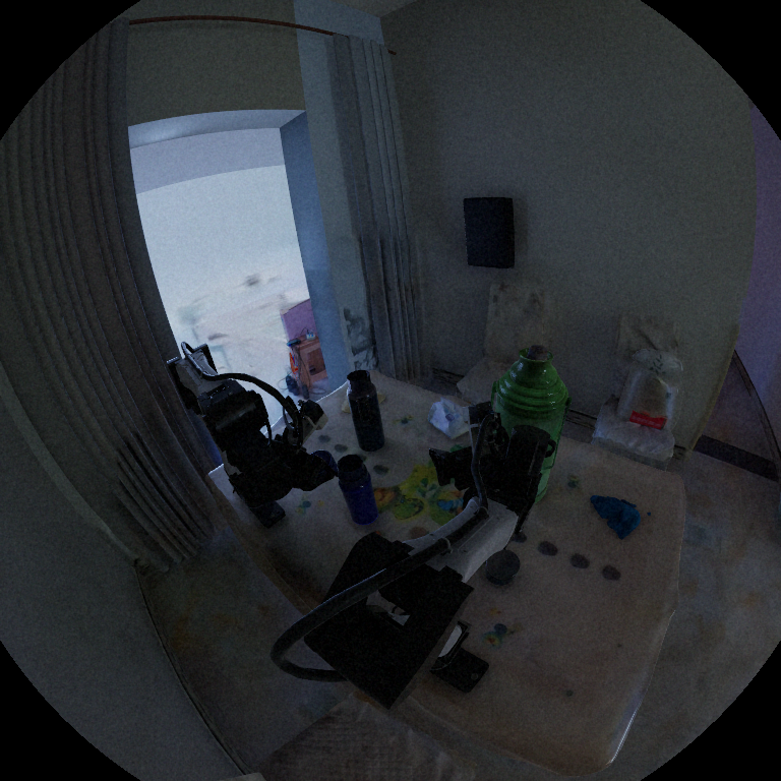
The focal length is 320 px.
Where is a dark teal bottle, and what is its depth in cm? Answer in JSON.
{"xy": [357, 391], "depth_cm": 85.7}
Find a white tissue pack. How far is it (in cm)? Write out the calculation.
Location: (445, 417)
Opposite edges: (440, 431), (459, 405)
Size in the image = √((459 - 440)² + (431 - 405)²) = 32 px
Physical size ≈ 10.1 cm
Depth = focal length × physical size / size in the image = 320 × 10.1 / 32 = 101.0 cm
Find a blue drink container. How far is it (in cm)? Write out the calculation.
Location: (353, 491)
Opposite edges: (342, 495), (372, 484)
Size in the image = √((372 - 342)² + (495 - 484)²) = 32 px
Physical size ≈ 7.0 cm
Depth = focal length × physical size / size in the image = 320 × 7.0 / 32 = 70.0 cm
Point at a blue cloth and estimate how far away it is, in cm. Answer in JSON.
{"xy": [625, 516], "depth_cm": 58.0}
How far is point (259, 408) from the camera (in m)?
0.438
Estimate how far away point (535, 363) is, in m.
0.552
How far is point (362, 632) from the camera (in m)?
0.189
